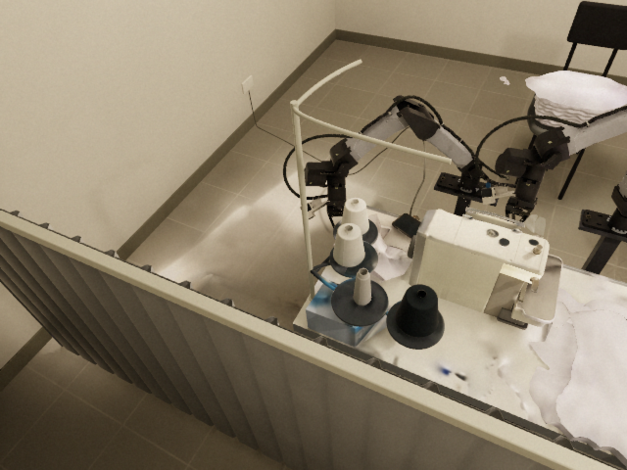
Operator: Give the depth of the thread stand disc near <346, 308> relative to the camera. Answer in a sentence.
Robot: The depth is 1.12 metres.
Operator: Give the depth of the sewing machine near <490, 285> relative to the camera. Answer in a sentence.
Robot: The depth is 1.17 metres.
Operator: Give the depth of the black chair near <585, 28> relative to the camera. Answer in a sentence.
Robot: The depth is 2.40 metres.
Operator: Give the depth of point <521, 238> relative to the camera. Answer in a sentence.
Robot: The depth is 1.12 metres.
